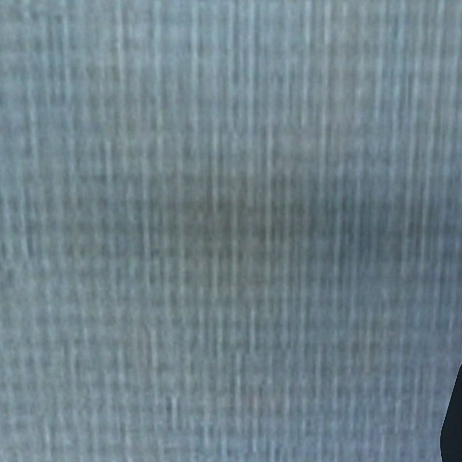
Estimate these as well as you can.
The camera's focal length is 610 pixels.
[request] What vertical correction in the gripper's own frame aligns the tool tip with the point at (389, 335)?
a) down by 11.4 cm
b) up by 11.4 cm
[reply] a
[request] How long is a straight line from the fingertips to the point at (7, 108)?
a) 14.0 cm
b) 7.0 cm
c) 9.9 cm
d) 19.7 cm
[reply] d
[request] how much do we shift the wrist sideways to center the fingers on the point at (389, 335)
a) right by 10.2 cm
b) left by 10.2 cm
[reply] a
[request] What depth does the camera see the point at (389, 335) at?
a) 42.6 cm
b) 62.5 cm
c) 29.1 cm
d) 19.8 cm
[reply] c
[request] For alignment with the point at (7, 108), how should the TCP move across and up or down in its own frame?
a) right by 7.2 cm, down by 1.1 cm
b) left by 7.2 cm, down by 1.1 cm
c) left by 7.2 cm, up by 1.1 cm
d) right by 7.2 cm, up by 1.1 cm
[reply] b
